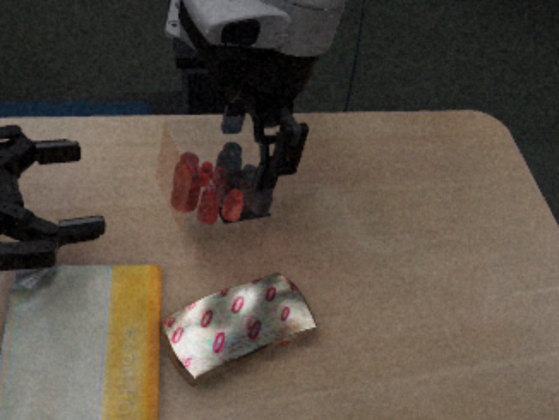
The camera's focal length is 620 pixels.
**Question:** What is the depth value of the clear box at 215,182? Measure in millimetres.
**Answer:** 640

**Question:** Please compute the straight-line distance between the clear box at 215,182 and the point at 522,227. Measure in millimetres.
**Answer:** 456

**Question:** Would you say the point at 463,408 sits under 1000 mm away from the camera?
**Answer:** yes

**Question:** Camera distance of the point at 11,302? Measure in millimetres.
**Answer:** 689

